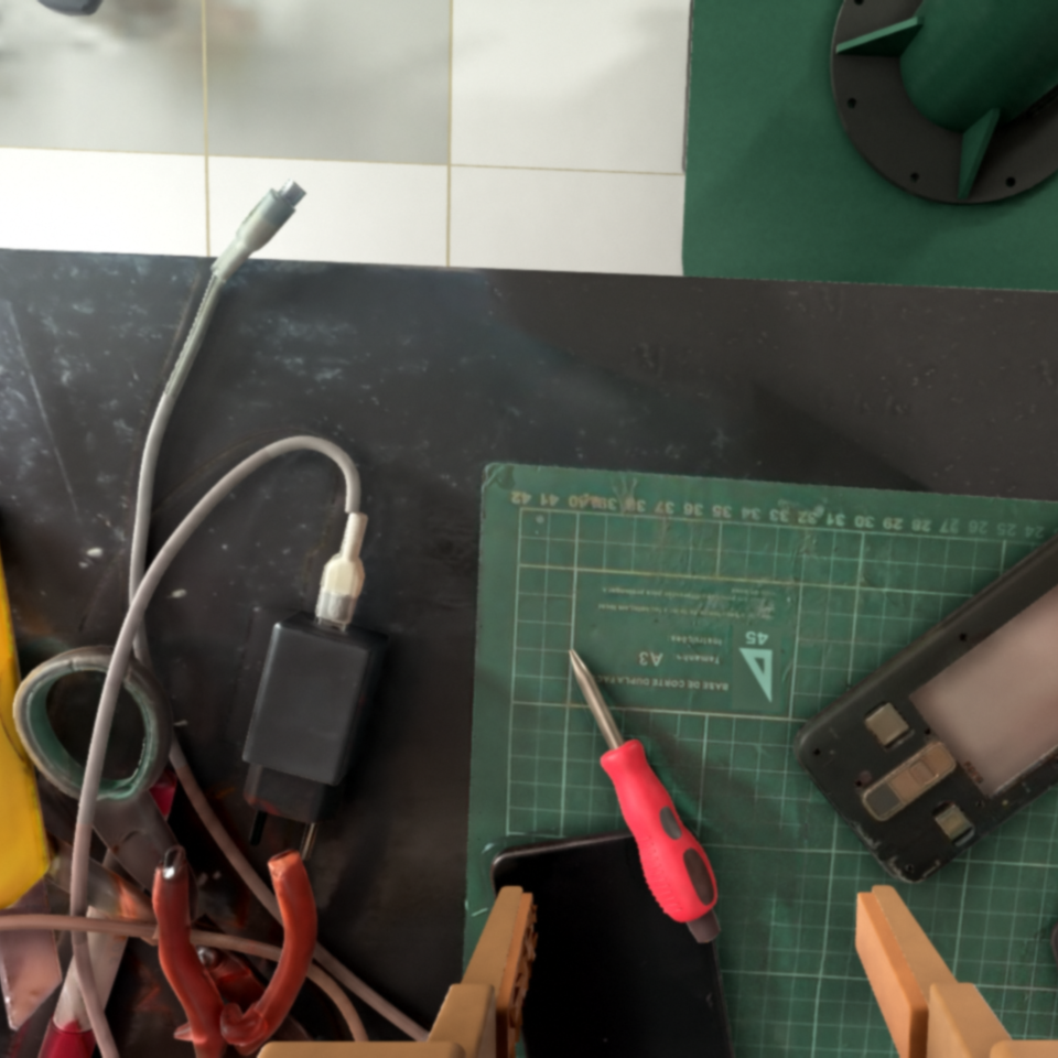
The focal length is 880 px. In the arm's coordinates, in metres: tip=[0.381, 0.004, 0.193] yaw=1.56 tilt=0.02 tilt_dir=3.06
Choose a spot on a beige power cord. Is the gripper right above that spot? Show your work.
Beige power cord: pixel (112, 927)
Going straight down, the gripper lands at: (669, 696)
Offset right in the picture ≈ -0.185 m
Offset up in the picture ≈ -0.067 m
Picture right, in the arm's axes = (cos(yaw), sin(yaw)) = (cos(1.56), sin(1.56)) = (0.011, 1.000)
Picture up, in the arm's axes = (-sin(yaw), cos(yaw)) = (-1.000, 0.011)
Move = offset right × picture right + offset up × picture up = -0.185 × (0.011, 1.000) + (-0.067) × (-1.000, 0.011) = (0.065, -0.186) m
New position = tip + move = (0.381, 0.004) + (0.065, -0.186) = (0.446, -0.182) m
Distance to move = √(0.065² + (-0.186)²) = 0.197 m
Lined up (within 0.02 m)? 0.197 ≥ 0.02, so no
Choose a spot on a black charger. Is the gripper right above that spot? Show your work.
Black charger: pixel (313, 675)
Going straight down, the gripper lands at: (669, 696)
Offset right in the picture ≈ -0.120 m
Offset up in the picture ≈ 0.014 m
Picture right, in the arm's axes = (cos(yaw), sin(yaw)) = (cos(1.56), sin(1.56)) = (0.011, 1.000)
Picture up, in the arm's axes = (-sin(yaw), cos(yaw)) = (-1.000, 0.011)
Move = offset right × picture right + offset up × picture up = -0.120 × (0.011, 1.000) + 0.014 × (-1.000, 0.011) = (-0.015, -0.120) m
New position = tip + move = (0.381, 0.004) + (-0.015, -0.120) = (0.366, -0.116) m
Distance to move = √((-0.015)² + (-0.120)²) = 0.121 m
Lined up (within 0.02 m)? 0.121 ≥ 0.02, so no
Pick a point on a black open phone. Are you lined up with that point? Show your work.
Black open phone: pixel (1048, 671)
Going straight down, the gripper lands at: (669, 696)
Offset right in the picture ≈ 0.136 m
Offset up in the picture ≈ 0.010 m
Picture right, in the arm's axes = (cos(yaw), sin(yaw)) = (cos(1.56), sin(1.56)) = (0.011, 1.000)
Picture up, in the arm's axes = (-sin(yaw), cos(yaw)) = (-1.000, 0.011)
Move = offset right × picture right + offset up × picture up = 0.136 × (0.011, 1.000) + 0.010 × (-1.000, 0.011) = (-0.009, 0.136) m
New position = tip + move = (0.381, 0.004) + (-0.009, 0.136) = (0.372, 0.140) m
Distance to move = √((-0.009)² + 0.136²) = 0.136 m
Lined up (within 0.02 m)? 0.136 ≥ 0.02, so no
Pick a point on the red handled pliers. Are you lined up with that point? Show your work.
Red handled pliers: pixel (209, 1026)
Going straight down, the gripper lands at: (669, 696)
Offset right in the picture ≈ -0.159 m
Offset up in the picture ≈ -0.109 m
Picture right, in the arm's axes = (cos(yaw), sin(yaw)) = (cos(1.56), sin(1.56)) = (0.011, 1.000)
Picture up, in the arm's axes = (-sin(yaw), cos(yaw)) = (-1.000, 0.011)
Move = offset right × picture right + offset up × picture up = -0.159 × (0.011, 1.000) + (-0.109) × (-1.000, 0.011) = (0.107, -0.160) m
New position = tip + move = (0.381, 0.004) + (0.107, -0.160) = (0.488, -0.156) m
Distance to move = √(0.107² + (-0.160)²) = 0.192 m
Lined up (within 0.02 m)? 0.192 ≥ 0.02, so no
